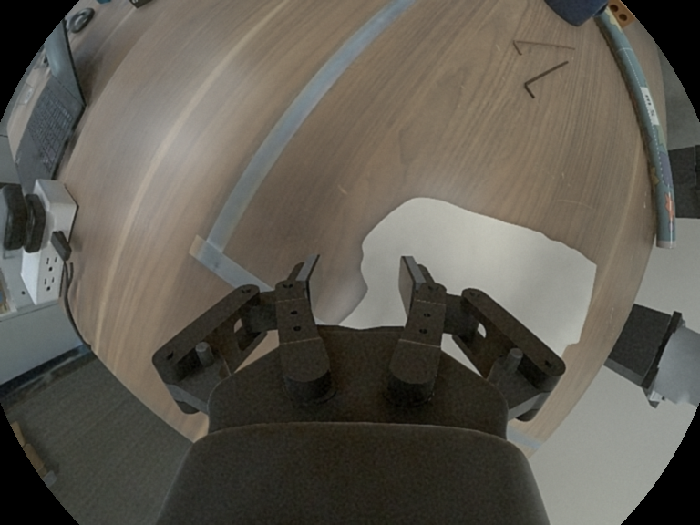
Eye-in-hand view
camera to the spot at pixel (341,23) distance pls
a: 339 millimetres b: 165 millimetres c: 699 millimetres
b: 165 millimetres

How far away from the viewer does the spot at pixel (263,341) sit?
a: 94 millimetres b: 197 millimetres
b: 197 millimetres

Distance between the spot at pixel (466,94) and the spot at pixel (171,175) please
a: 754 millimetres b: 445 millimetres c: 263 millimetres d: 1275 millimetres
c: 263 millimetres

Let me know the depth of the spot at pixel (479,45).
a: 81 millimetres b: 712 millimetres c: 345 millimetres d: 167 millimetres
d: 167 millimetres

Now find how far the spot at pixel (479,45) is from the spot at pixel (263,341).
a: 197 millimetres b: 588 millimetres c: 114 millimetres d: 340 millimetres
d: 340 millimetres

